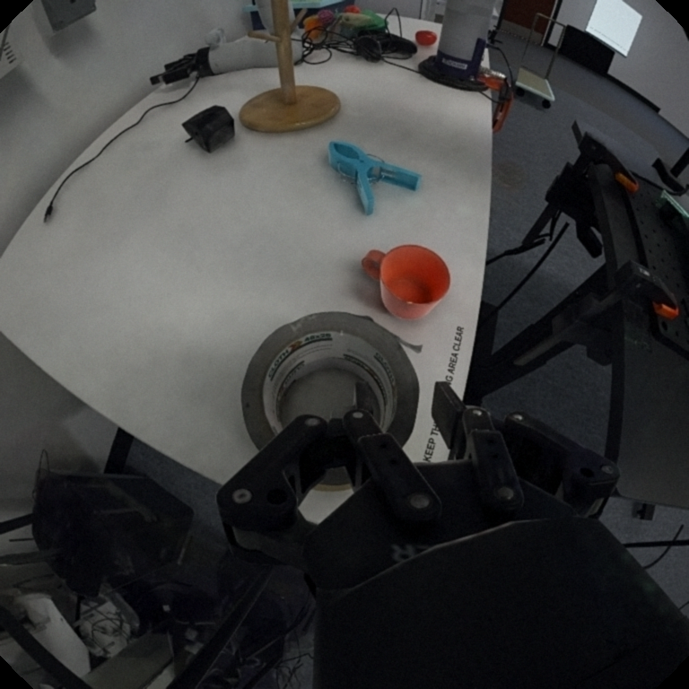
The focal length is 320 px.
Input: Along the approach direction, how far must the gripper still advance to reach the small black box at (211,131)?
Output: 9.7 inches.
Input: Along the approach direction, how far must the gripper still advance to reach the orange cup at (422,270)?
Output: 4.8 inches.
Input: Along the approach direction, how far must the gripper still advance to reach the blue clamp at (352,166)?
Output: 8.2 inches.
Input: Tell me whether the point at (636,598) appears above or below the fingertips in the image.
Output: Below.
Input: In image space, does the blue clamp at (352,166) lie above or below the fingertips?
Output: Above.
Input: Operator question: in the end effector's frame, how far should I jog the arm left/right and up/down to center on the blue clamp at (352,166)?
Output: Left: 0.8 inches / up: 7.1 inches.
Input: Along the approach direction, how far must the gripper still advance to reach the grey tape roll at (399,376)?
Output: 0.3 inches.
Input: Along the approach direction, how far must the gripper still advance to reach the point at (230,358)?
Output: 3.5 inches.
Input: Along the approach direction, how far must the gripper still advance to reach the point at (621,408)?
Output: 0.4 inches.
